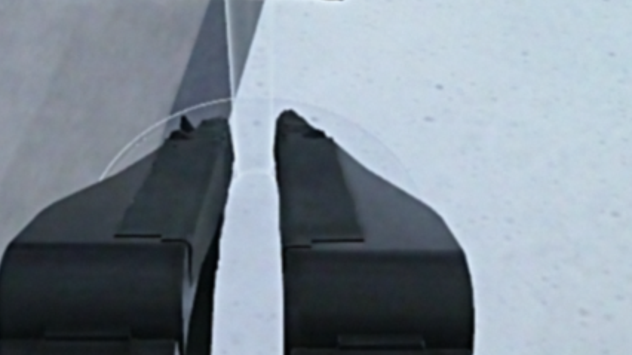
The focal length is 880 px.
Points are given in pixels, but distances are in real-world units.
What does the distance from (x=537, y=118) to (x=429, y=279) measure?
0.940 ft

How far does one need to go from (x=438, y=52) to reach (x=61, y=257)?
31.0 cm

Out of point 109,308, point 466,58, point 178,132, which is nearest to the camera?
point 109,308

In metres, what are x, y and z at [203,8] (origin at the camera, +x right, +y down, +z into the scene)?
(-0.218, -0.329, 1.703)

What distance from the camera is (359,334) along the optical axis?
0.087m

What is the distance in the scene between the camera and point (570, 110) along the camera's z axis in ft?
1.198

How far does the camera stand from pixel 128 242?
0.297 feet

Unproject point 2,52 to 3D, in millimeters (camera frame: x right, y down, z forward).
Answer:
(-583, -232, 1609)

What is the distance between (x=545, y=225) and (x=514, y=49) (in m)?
0.090

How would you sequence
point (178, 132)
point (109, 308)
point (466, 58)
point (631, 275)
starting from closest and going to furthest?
point (109, 308) → point (178, 132) → point (631, 275) → point (466, 58)

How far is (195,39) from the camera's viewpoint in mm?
1652

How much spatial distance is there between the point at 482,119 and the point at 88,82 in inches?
51.77

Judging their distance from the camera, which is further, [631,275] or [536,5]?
[536,5]

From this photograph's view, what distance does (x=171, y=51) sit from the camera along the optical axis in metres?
1.631

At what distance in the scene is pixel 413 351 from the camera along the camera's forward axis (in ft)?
0.286

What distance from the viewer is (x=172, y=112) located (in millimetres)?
1542

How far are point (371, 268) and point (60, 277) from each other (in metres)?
0.031

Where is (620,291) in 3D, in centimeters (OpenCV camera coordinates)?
(10.7, 4.0, 31.6)

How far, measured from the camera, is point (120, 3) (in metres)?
1.700

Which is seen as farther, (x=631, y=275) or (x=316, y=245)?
(x=631, y=275)

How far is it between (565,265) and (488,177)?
44 mm

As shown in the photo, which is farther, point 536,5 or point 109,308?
point 536,5

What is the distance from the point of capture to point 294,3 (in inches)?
15.57
